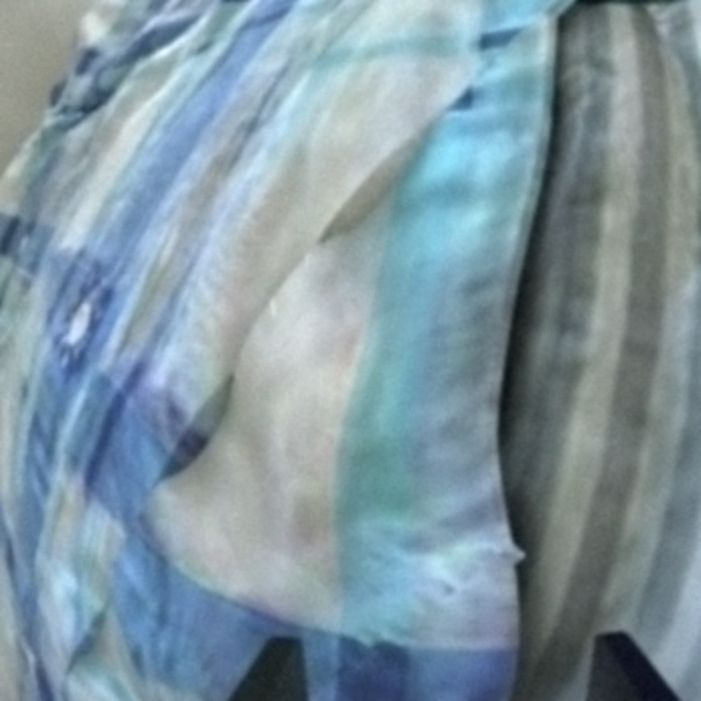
Operator: Compute the depth of point (566, 248) in camera coordinates. No need to be exact.
Robot: 12 cm
Operator: How much distance separates the camera from point (63, 568)? No need to be exact.
Robot: 21 cm
Operator: What distance is there between point (566, 248) and point (284, 294)? No need to be exact.
Robot: 9 cm
Operator: Does point (284, 294) lie beyond 8 cm of the camera? Yes or no?
Robot: yes
Operator: How far away does point (519, 341) sit from the point where this was shot? No need to be exact.
Robot: 12 cm
